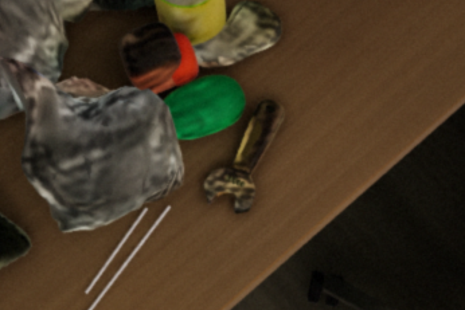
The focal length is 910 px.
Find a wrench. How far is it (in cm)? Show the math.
Pixel: (235, 185)
Endpoints: (227, 195), (262, 100)
Span in pixels = √((262 - 227)² + (195 - 100)²) = 101 px
Actual span ≈ 10.3 cm
Depth = focal length · actual span / span in pixels = 910 · 10.3 / 101 = 92.8 cm
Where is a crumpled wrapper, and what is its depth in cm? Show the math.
Pixel: (246, 26)
Endpoints: (210, 66), (271, 9)
Span in pixels = √((271 - 210)² + (66 - 9)²) = 83 px
Actual span ≈ 8.7 cm
Depth = focal length · actual span / span in pixels = 910 · 8.7 / 83 = 95.4 cm
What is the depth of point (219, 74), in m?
0.925
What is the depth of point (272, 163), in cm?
89.8
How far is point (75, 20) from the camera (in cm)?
92.2
